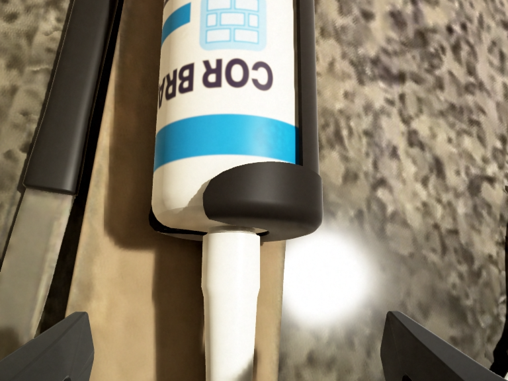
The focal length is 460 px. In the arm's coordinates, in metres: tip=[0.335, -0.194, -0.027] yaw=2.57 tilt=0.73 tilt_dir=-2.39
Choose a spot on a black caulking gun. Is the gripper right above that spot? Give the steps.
Black caulking gun: pixel (277, 202)
Going straight down, the gripper lands at: (229, 329)
Offset right in the image ≈ 0.008 m
Offset up in the image ≈ 0.031 m
Image right, in the arm's axes = (cos(yaw), sin(yaw)) = (cos(2.57), sin(2.57)) = (-0.841, 0.541)
Image up, in the arm's axes = (-sin(yaw), cos(yaw)) = (-0.541, -0.841)
Move = offset right * image right + offset up * image up = 0.008 * (-0.841, 0.541) + 0.031 * (-0.541, -0.841) = (-0.023, -0.022) m
Goal = tip + move = (0.335, -0.194) + (-0.023, -0.022) = (0.312, -0.216) m
Distance to move = sqrt((-0.023)^2 + (-0.022)^2) = 0.032 m
Lined up (within 0.02 m)? 0.032 >= 0.02, so no
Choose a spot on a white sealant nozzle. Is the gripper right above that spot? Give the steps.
White sealant nozzle: pixel (227, 284)
Going straight down, the gripper lands at: (229, 329)
Offset right in the image ≈ -0.001 m
Offset up in the image ≈ 0.012 m
Image right, in the arm's axes = (cos(yaw), sin(yaw)) = (cos(2.57), sin(2.57)) = (-0.841, 0.541)
Image up, in the arm's axes = (-sin(yaw), cos(yaw)) = (-0.541, -0.841)
Move = offset right * image right + offset up * image up = -0.001 * (-0.841, 0.541) + 0.012 * (-0.541, -0.841) = (-0.006, -0.011) m
Goal = tip + move = (0.335, -0.194) + (-0.006, -0.011) = (0.329, -0.205) m
Distance to move = sqrt((-0.006)^2 + (-0.011)^2) = 0.013 m
Lined up (within 0.02 m)? 0.013 < 0.02, so yes
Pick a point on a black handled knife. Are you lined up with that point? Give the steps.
Black handled knife: pixel (69, 143)
Going straight down, the gripper lands at: (229, 329)
Offset right in the image ≈ -0.052 m
Offset up in the image ≈ 0.064 m
Image right, in the arm's axes = (cos(yaw), sin(yaw)) = (cos(2.57), sin(2.57)) = (-0.841, 0.541)
Image up, in the arm's axes = (-sin(yaw), cos(yaw)) = (-0.541, -0.841)
Move = offset right * image right + offset up * image up = -0.052 * (-0.841, 0.541) + 0.064 * (-0.541, -0.841) = (0.009, -0.082) m
Goal = tip + move = (0.335, -0.194) + (0.009, -0.082) = (0.344, -0.276) m
Distance to move = sqrt(0.009^2 + (-0.082)^2) = 0.082 m
Lined up (within 0.02 m)? 0.082 >= 0.02, so no
